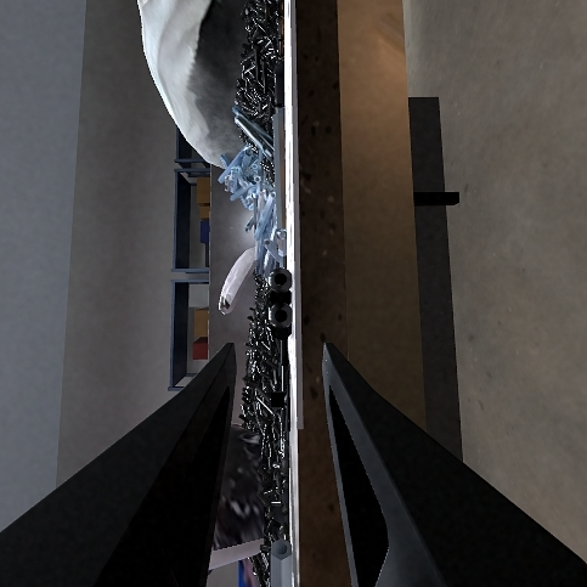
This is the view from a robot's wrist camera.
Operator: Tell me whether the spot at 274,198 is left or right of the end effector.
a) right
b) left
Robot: b) left
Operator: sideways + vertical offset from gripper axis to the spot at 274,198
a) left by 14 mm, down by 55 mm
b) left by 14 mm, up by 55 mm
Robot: a) left by 14 mm, down by 55 mm
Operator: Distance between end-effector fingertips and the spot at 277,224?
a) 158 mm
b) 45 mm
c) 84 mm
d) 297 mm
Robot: d) 297 mm
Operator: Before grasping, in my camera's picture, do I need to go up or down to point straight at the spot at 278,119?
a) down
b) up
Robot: b) up
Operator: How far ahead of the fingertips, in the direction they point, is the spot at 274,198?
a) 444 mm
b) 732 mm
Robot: a) 444 mm
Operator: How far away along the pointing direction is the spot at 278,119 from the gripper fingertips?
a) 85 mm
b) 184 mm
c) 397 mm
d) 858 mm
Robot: c) 397 mm
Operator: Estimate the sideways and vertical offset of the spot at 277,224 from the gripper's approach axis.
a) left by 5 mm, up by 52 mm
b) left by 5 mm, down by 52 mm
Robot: b) left by 5 mm, down by 52 mm
